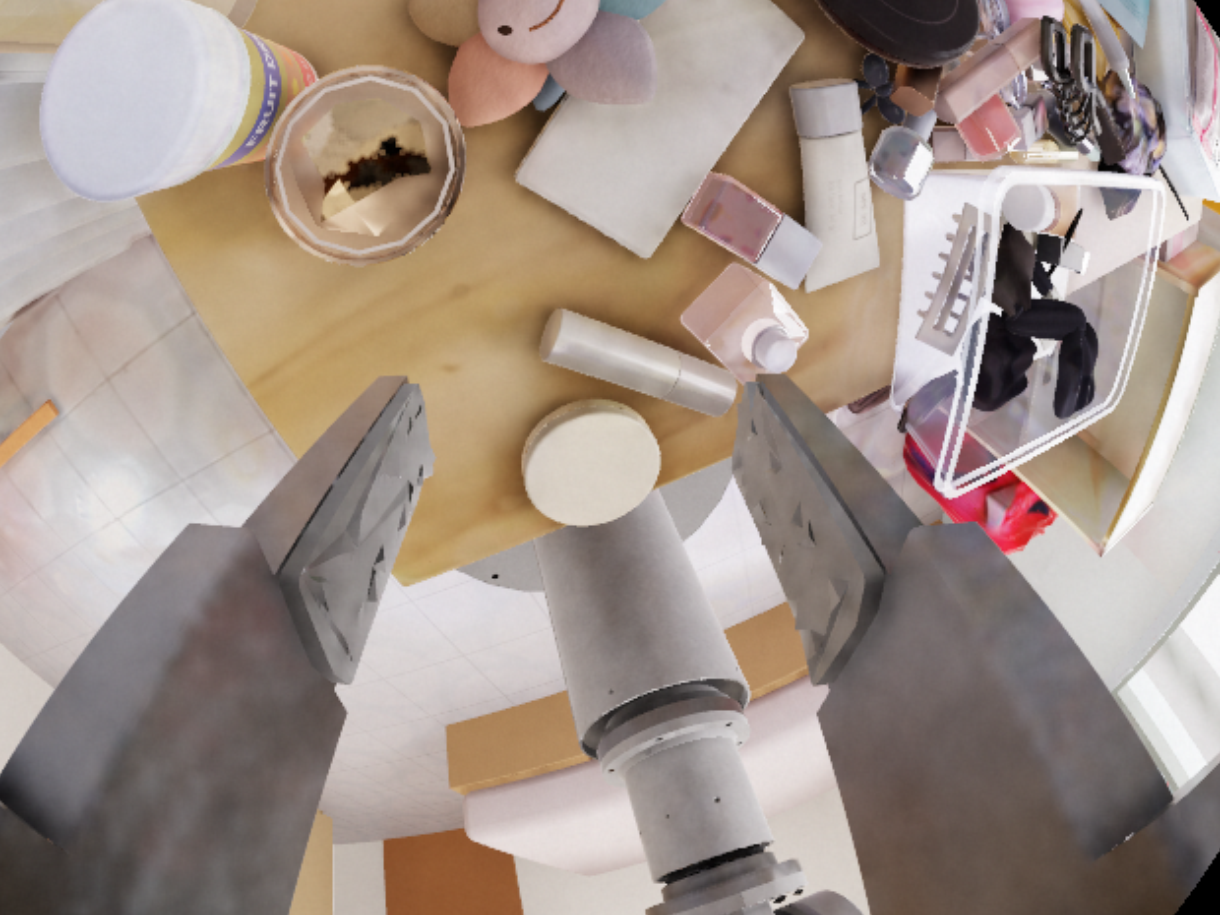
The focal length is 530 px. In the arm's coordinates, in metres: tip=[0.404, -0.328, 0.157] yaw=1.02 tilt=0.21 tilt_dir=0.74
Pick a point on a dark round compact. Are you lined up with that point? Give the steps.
Dark round compact: pixel (919, 10)
Going straight down, the gripper lands at: (502, 224)
Offset right in the picture: about 0.178 m
Offset up in the picture: about 0.117 m
Picture right, in the arm's axes = (cos(yaw), sin(yaw)) = (cos(1.02), sin(1.02)) = (0.523, 0.852)
Picture up, in the arm's axes = (-sin(yaw), cos(yaw)) = (-0.852, 0.523)
Move = offset right * picture right + offset up * picture up = 0.178 * (0.523, 0.852) + 0.117 * (-0.852, 0.523) = (-0.007, 0.213) m
Goal = tip + move = (0.404, -0.328) + (-0.007, 0.213) = (0.397, -0.115) m
Distance to move = sqrt((-0.007)^2 + 0.213^2) = 0.213 m
Lined up (within 0.02 m)? 0.213 >= 0.02, so no
